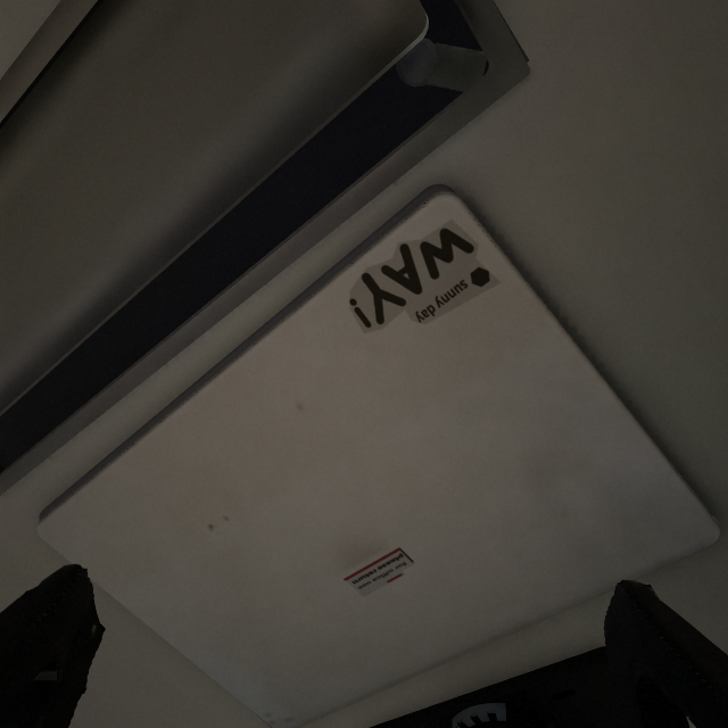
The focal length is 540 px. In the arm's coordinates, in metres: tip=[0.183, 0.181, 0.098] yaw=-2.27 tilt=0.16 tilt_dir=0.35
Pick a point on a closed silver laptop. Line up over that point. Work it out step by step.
Closed silver laptop: pixel (471, 463)
Spot straight below the gripper: (411, 309)
Gap right in the image ~ 0.036 m
Gap up in the image ~ -0.078 m
Image right, in the arm's axes = (cos(yaw), sin(yaw)) = (cos(-2.27), sin(-2.27)) = (-0.644, -0.765)
Image up, in the arm's axes = (-sin(yaw), cos(yaw)) = (0.765, -0.644)
Move = gap right * image right + gap up * image up = 0.036 * (-0.644, -0.765) + (-0.078) * (0.765, -0.644) = (-0.083, 0.023) m
Goal = tip + move = (0.183, 0.181) + (-0.083, 0.023) = (0.100, 0.204) m
Distance to move = sqrt((-0.083)**2 + 0.023**2) = 0.086 m
Already lined up (within 0.02 m)? 0.086 >= 0.02, so no
